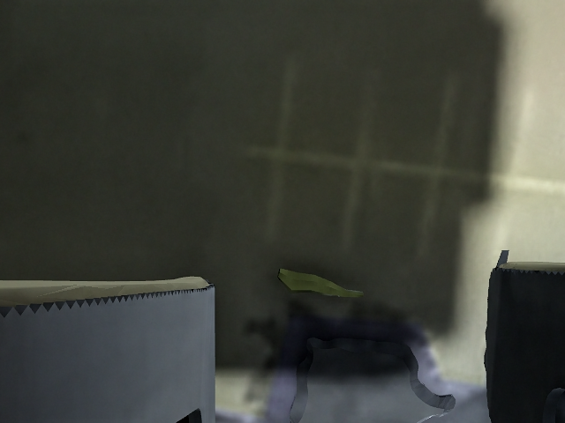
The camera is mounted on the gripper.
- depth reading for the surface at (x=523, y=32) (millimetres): 97
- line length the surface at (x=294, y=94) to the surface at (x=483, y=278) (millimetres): 36
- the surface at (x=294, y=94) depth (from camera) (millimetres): 99
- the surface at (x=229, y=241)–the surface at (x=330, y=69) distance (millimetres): 26
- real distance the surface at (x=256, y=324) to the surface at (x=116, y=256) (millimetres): 21
